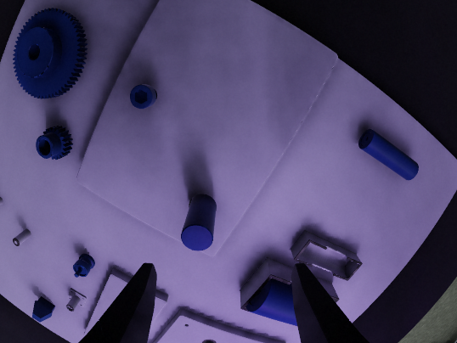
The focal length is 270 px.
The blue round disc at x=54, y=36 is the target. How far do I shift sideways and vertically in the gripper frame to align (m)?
Shift 0.107 m left and 0.089 m up.
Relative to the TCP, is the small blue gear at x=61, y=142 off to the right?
no
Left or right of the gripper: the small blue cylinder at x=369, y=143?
Right, I think.
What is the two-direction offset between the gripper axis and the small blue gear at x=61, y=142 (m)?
It's 0.108 m left and 0.021 m up in the gripper's frame.
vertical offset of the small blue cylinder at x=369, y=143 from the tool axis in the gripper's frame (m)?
The up/down offset of the small blue cylinder at x=369, y=143 from the tool axis, in the gripper's own frame, is 0.024 m up.
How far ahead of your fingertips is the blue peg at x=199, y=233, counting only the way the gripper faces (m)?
Still 0.023 m.
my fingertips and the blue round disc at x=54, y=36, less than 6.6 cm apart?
no
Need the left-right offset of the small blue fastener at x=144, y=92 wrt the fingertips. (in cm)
Looks like 4.2 cm left.
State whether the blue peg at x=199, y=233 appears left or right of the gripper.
Looks like left.
